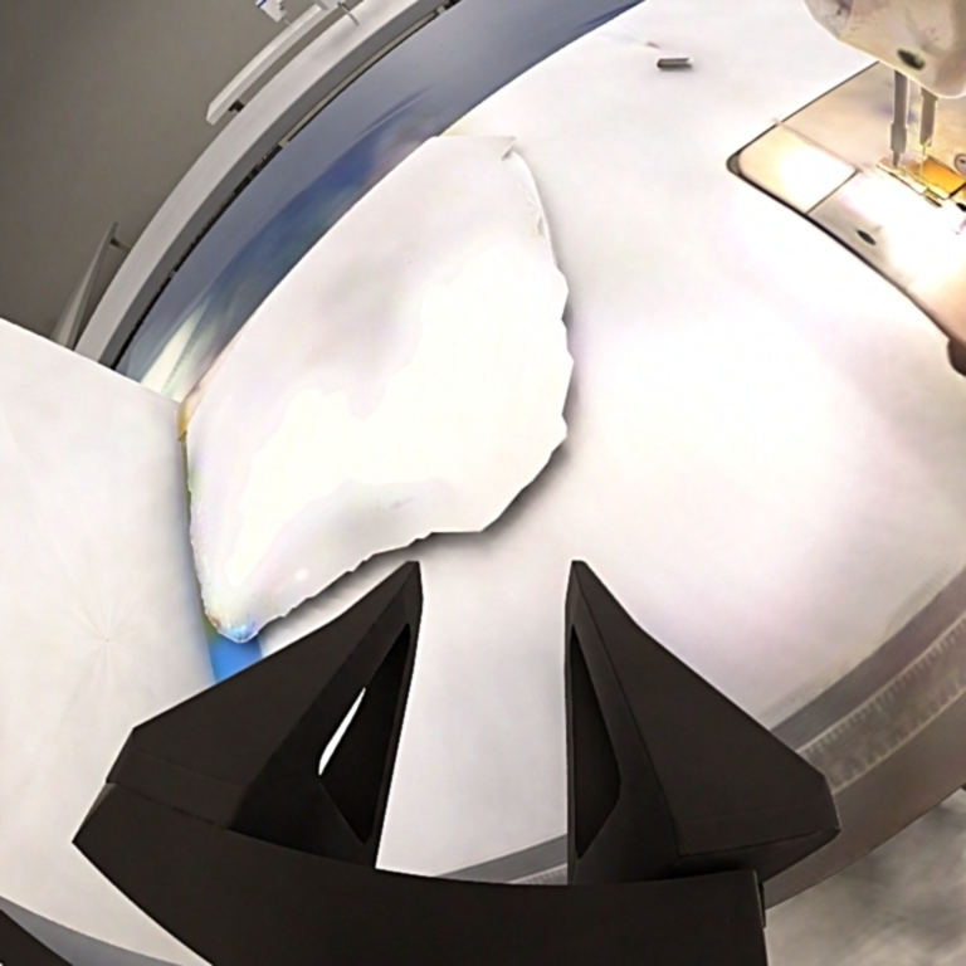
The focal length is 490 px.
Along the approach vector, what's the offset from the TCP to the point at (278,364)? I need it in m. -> 0.231 m
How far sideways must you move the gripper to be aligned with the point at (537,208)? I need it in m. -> right: 0.010 m
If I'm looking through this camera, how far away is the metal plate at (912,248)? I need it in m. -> 0.147 m
